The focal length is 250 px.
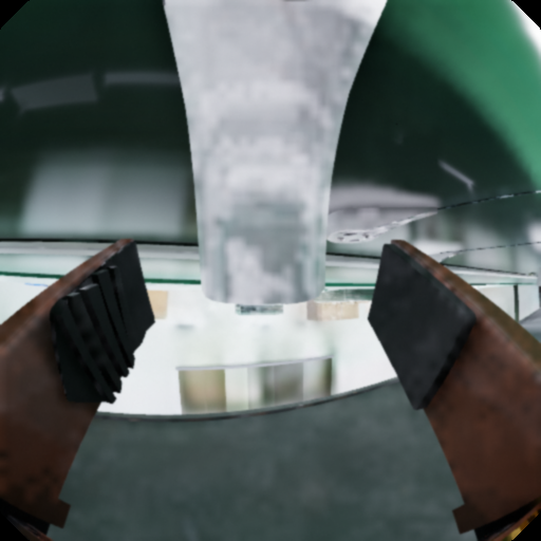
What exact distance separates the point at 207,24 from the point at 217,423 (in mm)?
791

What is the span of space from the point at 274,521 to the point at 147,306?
1.402 feet

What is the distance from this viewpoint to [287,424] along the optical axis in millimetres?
631

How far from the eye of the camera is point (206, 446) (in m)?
0.492

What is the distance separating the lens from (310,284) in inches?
2.88

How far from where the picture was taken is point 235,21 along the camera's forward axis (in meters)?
0.028

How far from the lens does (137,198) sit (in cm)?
14.7

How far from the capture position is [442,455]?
343 millimetres

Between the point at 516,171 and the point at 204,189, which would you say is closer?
the point at 204,189

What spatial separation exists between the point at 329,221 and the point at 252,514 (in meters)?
0.449

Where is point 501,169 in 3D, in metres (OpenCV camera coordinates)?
(0.136, -0.059, 0.093)

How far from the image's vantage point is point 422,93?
6.1 cm

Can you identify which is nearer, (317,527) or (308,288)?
(308,288)

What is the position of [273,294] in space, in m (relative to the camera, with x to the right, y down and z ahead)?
(0.001, 0.007, 0.071)

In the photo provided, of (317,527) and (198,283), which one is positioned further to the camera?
(198,283)

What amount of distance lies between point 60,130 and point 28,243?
245mm

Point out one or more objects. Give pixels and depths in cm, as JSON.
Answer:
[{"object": "white curved shell", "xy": [246, 193], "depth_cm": 6.2}]

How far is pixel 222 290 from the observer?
0.072 m
